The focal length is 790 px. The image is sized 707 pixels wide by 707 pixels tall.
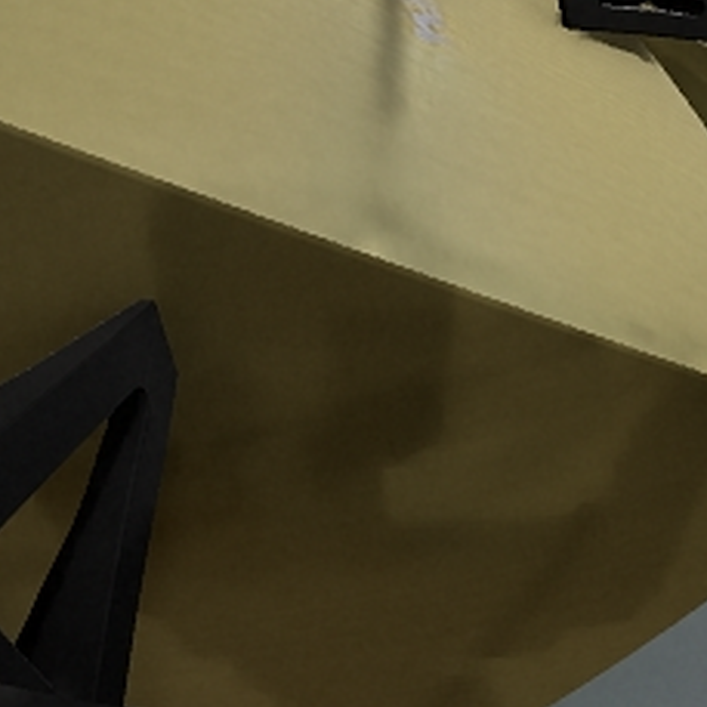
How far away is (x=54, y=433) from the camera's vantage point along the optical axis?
0.293 ft

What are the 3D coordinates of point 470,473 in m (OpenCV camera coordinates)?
(0.022, 0.023, 0.148)

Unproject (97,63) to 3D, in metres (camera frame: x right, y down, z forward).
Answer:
(-0.042, -0.045, 0.115)

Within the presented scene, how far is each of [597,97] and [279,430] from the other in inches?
5.58

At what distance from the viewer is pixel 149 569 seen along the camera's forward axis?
0.176 metres

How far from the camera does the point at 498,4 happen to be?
0.239 meters

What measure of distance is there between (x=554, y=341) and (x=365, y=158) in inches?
1.71

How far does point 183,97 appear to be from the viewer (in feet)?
0.391

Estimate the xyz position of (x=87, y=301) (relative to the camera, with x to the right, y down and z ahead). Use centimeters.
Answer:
(-4.1, -0.7, 11.9)

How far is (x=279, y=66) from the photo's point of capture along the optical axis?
14.0 centimetres

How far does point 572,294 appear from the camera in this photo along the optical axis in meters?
0.128

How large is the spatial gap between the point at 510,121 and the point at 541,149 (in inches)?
0.40

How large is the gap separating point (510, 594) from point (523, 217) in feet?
0.310

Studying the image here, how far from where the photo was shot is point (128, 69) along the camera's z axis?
118 mm

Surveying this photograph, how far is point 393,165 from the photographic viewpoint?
132 millimetres

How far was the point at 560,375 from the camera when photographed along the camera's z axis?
0.129 metres

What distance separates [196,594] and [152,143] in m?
0.116
